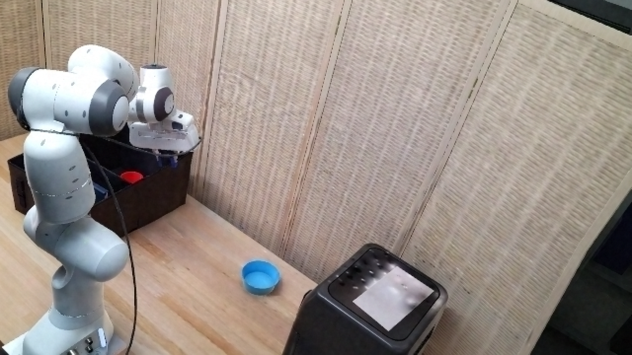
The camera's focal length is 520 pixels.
### I'd like the distance from the camera to the blue bowl seen at (255,274).
approximately 1.66 m

### Depth reading at the pale grey rectangle seen at (404,292)?
approximately 1.29 m

### Along the camera's optical axis, how much farther is the spot at (140,28) than the spot at (485,69)?
approximately 0.72 m

### What is the Euclidean distance between the spot at (61,64) and the spot at (146,216)?
approximately 0.73 m

### What's the z-distance of the spot at (354,319) from the camera?
approximately 1.19 m

### Tell me the distance from the viewpoint to the spot at (370,264).
approximately 1.34 m

